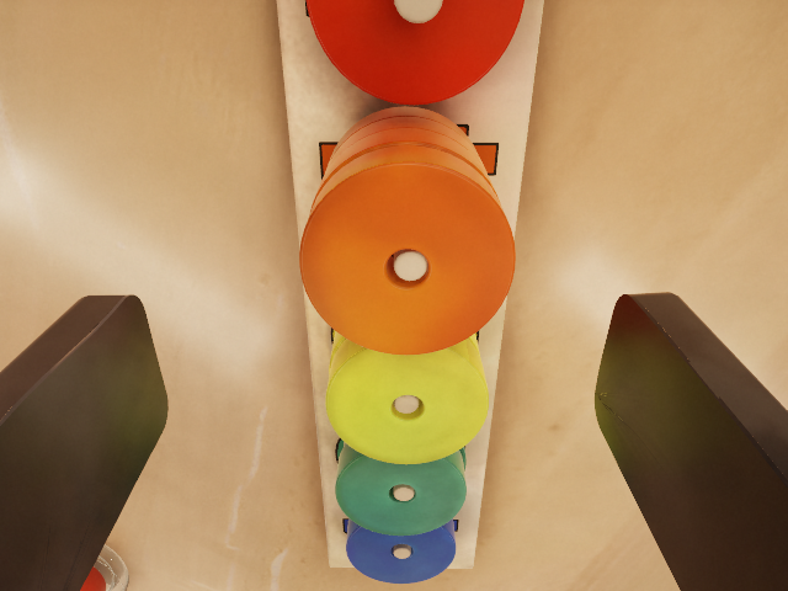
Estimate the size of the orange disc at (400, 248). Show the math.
True size ≈ 3.6 cm
Opposite edges: (309, 217), (510, 285)
Size in pixels = √((510 - 309)² + (285 - 217)²) = 212 px
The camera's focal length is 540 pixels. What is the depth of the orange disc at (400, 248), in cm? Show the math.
Distance = focal length × true size / size in pixels = 540 × 3.6 / 212 = 9.2 cm
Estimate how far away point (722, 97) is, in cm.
12.9
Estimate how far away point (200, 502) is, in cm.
20.2
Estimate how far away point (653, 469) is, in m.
0.062
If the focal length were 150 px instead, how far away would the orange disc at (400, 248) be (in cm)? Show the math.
Distance = focal length × true size / size in pixels = 150 × 3.6 / 212 = 2.5 cm
